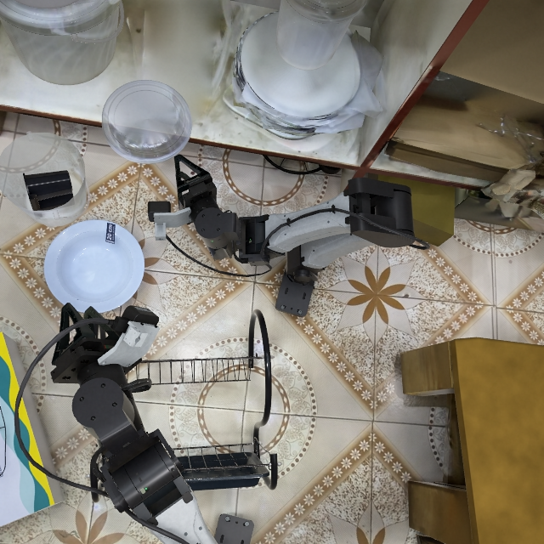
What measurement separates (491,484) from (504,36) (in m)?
0.743

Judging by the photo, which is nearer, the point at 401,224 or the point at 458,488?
the point at 401,224

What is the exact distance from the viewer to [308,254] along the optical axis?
119.3 centimetres

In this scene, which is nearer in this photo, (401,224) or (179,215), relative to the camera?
(401,224)

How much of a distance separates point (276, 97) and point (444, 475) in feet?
2.696

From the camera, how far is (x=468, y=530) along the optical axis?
3.460 feet

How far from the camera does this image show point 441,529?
3.752 ft

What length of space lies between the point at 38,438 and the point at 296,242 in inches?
23.47

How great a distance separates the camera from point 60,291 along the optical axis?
1260 mm

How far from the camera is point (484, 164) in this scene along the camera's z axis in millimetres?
1259

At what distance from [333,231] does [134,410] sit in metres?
0.458

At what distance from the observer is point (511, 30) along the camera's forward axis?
1040mm

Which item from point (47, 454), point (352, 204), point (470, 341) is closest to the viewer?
point (352, 204)

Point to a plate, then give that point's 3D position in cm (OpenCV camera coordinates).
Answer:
[94,263], at (-37.4, -1.7, 131.5)

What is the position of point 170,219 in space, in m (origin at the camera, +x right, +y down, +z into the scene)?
(-0.188, -0.097, 1.155)

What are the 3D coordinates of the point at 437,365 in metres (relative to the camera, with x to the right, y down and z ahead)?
(0.311, 0.177, 1.173)

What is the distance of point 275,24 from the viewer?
3.922 feet

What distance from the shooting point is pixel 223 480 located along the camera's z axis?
3.486 feet

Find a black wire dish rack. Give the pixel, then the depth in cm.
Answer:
(223, 477), 104.9 cm
